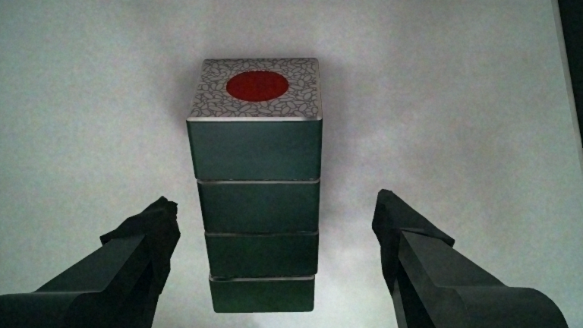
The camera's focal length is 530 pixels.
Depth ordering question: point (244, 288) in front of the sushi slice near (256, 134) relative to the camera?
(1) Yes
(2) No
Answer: (2) No
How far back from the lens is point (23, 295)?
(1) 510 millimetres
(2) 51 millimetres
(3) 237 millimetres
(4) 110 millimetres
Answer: (4) 110 millimetres
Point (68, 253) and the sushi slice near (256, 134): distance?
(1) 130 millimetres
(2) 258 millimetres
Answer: (1) 130 millimetres
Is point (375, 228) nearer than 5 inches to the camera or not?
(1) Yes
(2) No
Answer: (2) No
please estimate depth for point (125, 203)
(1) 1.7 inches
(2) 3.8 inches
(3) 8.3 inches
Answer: (3) 8.3 inches
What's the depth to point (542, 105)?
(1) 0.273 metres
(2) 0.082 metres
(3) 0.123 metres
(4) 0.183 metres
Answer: (4) 0.183 metres
